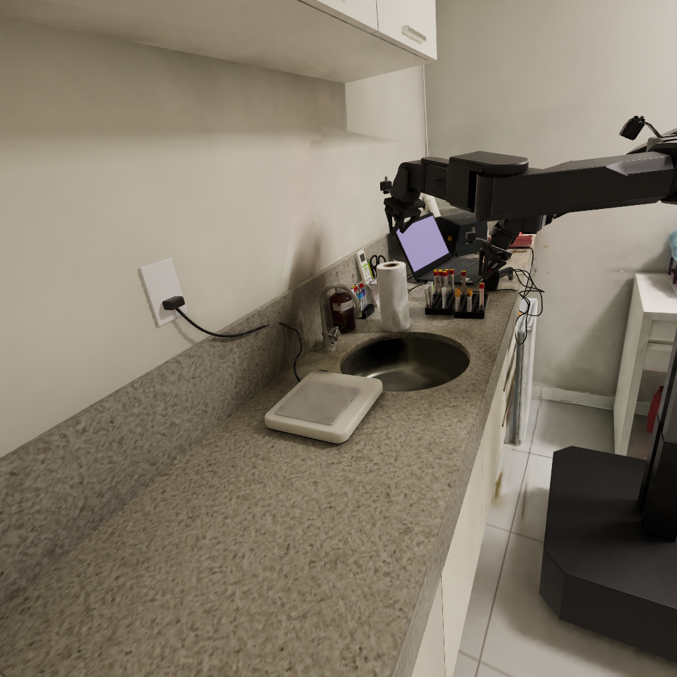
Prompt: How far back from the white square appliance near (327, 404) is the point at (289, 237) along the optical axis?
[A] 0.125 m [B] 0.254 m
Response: [B] 0.254 m

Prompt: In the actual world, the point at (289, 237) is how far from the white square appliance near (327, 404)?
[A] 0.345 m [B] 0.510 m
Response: [B] 0.510 m

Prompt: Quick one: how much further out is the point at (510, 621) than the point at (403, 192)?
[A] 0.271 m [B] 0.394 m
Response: [A] 0.271 m

